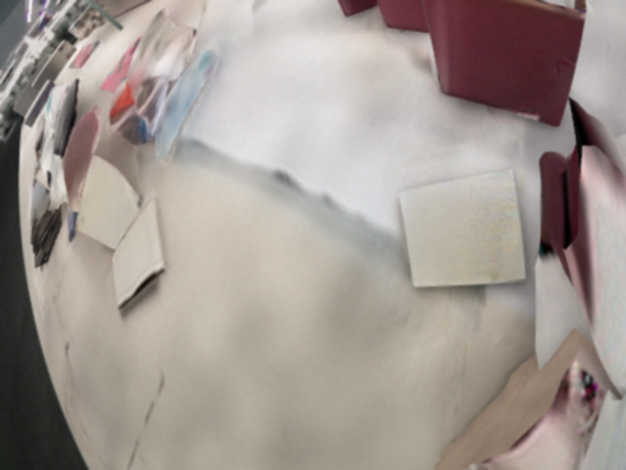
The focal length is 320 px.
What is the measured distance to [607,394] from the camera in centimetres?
14.5

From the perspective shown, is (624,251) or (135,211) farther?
(135,211)

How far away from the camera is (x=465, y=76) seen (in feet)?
1.37

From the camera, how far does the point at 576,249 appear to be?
0.20m

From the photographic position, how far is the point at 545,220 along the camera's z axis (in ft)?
0.86

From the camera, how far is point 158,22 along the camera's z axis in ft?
2.99

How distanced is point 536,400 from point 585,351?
0.182 feet

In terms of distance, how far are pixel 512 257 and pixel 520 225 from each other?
0.04 m

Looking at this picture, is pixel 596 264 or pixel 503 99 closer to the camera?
pixel 596 264

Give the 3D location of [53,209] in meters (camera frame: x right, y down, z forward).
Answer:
(-1.100, -0.106, 1.052)

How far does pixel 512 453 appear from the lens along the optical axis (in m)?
0.17

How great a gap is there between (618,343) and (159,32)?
131.6 centimetres

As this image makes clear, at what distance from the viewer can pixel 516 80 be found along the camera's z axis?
1.175 feet

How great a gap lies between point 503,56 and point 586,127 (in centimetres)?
18.7

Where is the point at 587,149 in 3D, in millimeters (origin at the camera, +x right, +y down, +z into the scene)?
(238, -74, 202)

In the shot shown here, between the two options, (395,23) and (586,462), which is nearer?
(586,462)

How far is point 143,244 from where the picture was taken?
692 millimetres
